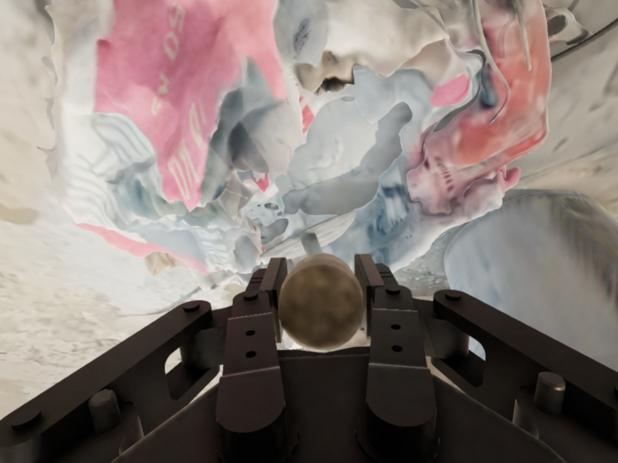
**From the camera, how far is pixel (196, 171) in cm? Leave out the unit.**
27.4

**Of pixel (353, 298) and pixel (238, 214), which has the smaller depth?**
pixel (353, 298)

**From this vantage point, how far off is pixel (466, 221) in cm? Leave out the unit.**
39.4

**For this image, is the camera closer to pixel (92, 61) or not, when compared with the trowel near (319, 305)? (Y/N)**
N

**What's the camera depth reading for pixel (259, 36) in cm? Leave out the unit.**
25.7

